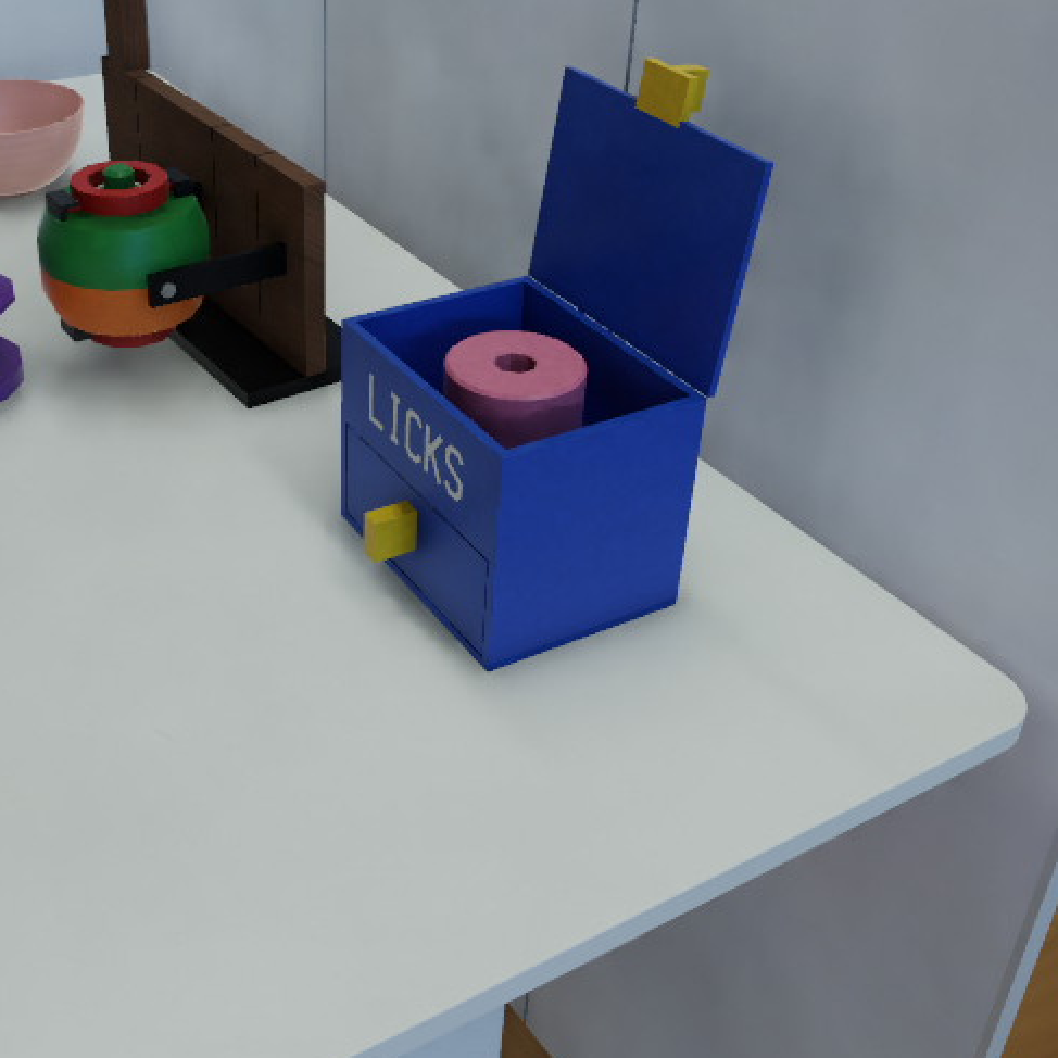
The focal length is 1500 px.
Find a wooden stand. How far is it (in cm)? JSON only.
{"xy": [246, 205], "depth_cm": 102.6}
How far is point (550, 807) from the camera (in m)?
0.698
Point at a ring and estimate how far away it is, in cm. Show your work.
Position in the image: (85, 196)
Endpoints: (70, 189), (173, 189)
Apparent size = 173 - 70 = 103 px
Physical size ~ 6.9 cm
Distance from the camera = focal length * physical size / apparent size = 1500 * 6.9 / 103 = 100.5 cm
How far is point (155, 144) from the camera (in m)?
1.130
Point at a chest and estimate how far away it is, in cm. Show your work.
Position in the image: (622, 511)
Endpoints: (467, 649), (594, 76)
Apparent size = sqrt((594 - 467)**2 + (649 - 76)**2) = 587 px
Physical size ~ 31.6 cm
Distance from the camera = focal length * physical size / apparent size = 1500 * 31.6 / 587 = 80.7 cm
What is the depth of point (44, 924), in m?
0.637
